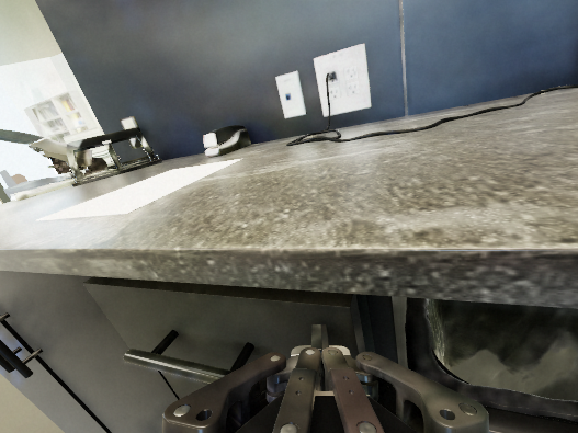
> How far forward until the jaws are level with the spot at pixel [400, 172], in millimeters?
Looks like 61 millimeters.
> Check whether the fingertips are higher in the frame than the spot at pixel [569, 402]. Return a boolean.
True.
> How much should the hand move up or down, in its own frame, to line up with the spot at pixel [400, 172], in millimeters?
The gripper's vertical error to the spot at pixel [400, 172], expressed in its own frame, is 136 millimeters up.
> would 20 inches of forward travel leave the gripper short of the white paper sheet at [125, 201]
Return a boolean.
false
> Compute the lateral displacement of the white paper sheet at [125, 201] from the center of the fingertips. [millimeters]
Just about 300 millimeters to the left.
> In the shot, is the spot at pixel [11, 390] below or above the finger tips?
The spot at pixel [11, 390] appears below the finger tips in the shot.
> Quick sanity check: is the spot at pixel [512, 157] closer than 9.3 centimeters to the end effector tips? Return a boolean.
false
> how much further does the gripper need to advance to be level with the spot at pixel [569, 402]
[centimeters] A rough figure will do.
4 centimeters or so.
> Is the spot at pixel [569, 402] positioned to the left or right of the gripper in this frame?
It's right for the spot at pixel [569, 402].
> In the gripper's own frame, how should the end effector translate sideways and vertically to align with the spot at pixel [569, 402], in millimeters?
Go 222 millimeters to the right and 73 millimeters down.
